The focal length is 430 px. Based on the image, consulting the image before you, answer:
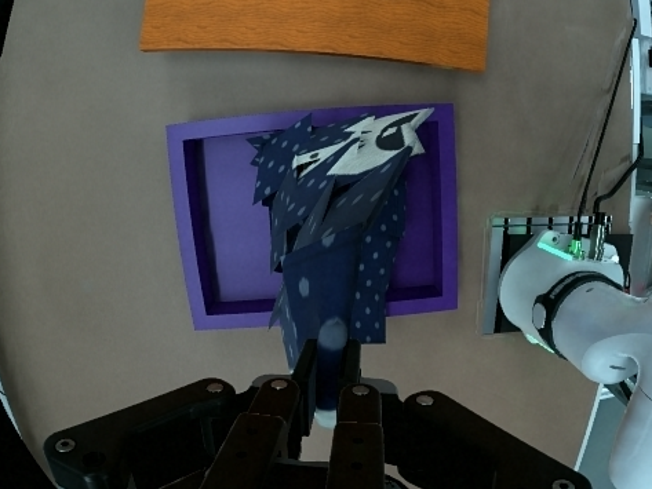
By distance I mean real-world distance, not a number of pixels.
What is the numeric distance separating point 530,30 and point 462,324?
475 mm

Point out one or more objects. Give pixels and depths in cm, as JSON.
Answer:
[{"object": "polka dot cloth", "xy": [346, 174], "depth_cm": 28.9}]

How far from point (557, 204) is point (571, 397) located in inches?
15.13

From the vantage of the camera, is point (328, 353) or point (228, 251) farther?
point (228, 251)

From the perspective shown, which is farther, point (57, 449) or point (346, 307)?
point (346, 307)

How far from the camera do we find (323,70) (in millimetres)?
568

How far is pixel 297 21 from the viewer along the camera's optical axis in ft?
1.594

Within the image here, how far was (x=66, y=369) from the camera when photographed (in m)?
0.677

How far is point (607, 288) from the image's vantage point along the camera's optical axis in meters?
0.440

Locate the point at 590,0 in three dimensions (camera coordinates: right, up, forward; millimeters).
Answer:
(423, 400, 532)

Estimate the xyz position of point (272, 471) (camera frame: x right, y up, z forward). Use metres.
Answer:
(-0.013, -0.051, 0.088)

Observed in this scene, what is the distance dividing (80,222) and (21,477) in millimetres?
714

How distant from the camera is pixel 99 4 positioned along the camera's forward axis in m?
0.536

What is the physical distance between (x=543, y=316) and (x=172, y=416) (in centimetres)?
50.6

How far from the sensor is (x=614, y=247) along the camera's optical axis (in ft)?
1.955

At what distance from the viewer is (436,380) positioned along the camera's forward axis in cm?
68.1

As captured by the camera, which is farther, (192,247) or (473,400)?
(473,400)

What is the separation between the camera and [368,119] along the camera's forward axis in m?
0.405
